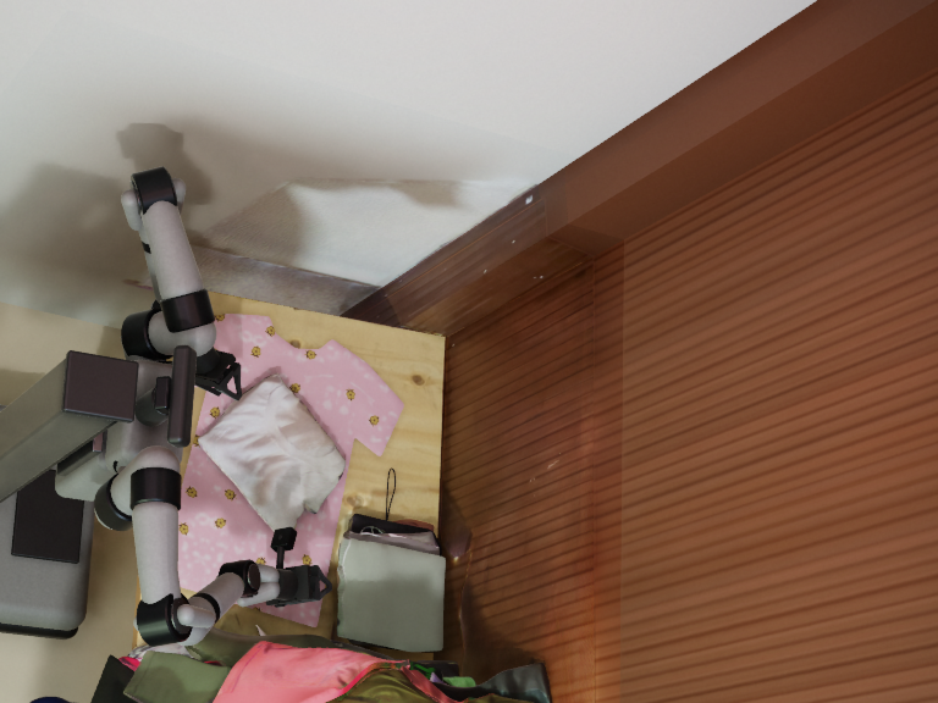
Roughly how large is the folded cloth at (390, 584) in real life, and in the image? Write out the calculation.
Actual span ~ 20.6 cm
Edge pixels: (388, 647), (392, 545)
Span in pixels = sqrt((392 - 388)**2 + (647 - 545)**2) = 102 px
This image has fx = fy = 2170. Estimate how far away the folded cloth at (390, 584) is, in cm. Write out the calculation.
Distance from the camera = focal length * actual span / span in pixels = 2170 * 20.6 / 102 = 438.3 cm
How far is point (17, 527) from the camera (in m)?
4.658
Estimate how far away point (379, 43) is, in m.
3.622
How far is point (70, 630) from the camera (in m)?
4.752
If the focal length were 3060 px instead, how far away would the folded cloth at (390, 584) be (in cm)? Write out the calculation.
Distance from the camera = focal length * actual span / span in pixels = 3060 * 20.6 / 102 = 618.0 cm
